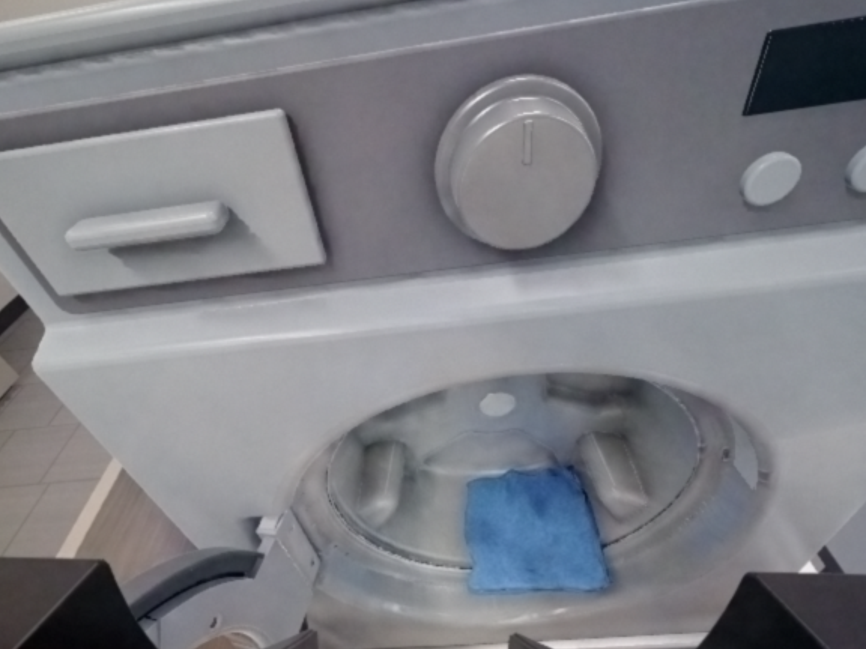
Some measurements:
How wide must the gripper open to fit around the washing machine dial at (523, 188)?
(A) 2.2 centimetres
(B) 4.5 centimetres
B
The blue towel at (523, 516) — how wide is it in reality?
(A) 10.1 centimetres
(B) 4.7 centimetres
A
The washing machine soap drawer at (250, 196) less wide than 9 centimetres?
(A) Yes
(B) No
A
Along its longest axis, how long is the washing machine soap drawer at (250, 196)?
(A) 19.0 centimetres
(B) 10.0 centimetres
B
